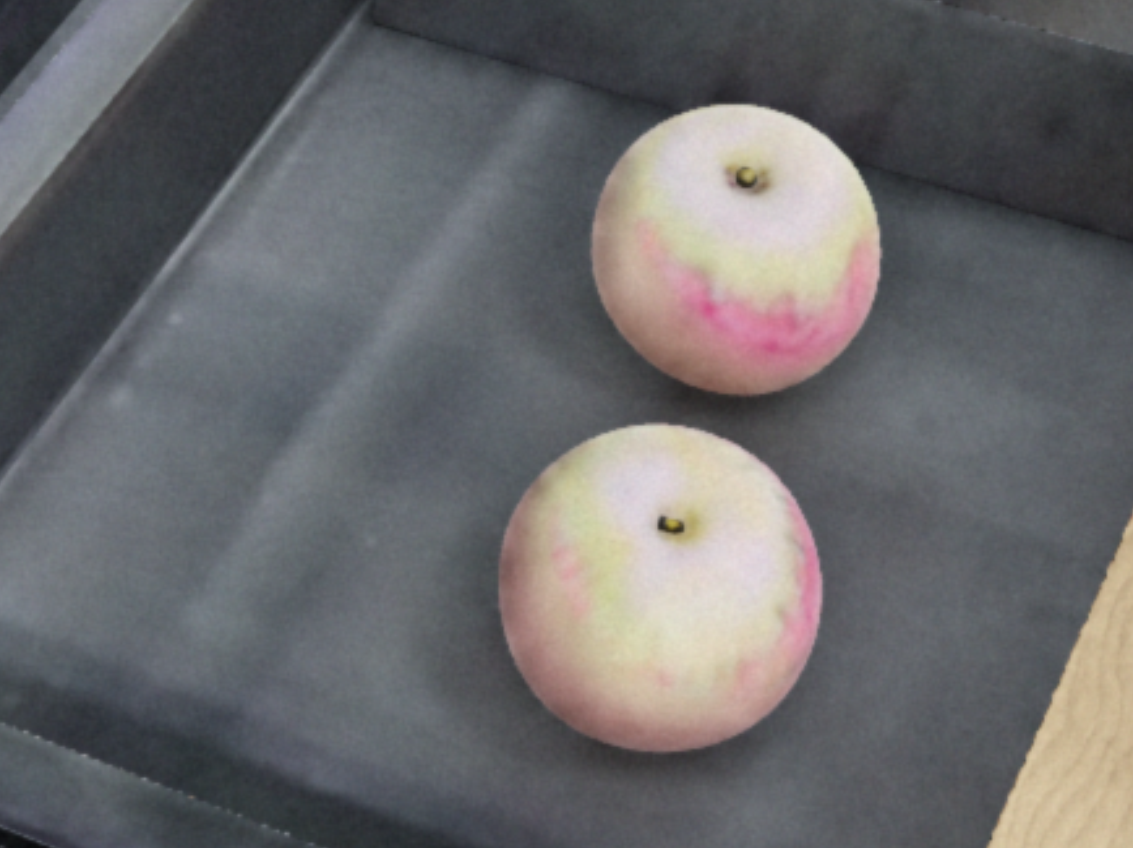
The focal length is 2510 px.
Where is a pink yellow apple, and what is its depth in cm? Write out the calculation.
Location: (698, 604)
Endpoints: (660, 425), (660, 750)
Size in pixels = 750 - 425 = 325 px
Actual size ≈ 8.2 cm
Distance from the camera = focal length × actual size / size in pixels = 2510 × 8.2 / 325 = 63.3 cm
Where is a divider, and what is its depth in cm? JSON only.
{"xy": [1089, 170], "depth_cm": 76.7}
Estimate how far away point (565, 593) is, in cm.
61.7
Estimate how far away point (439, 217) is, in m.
0.780
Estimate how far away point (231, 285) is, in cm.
76.4
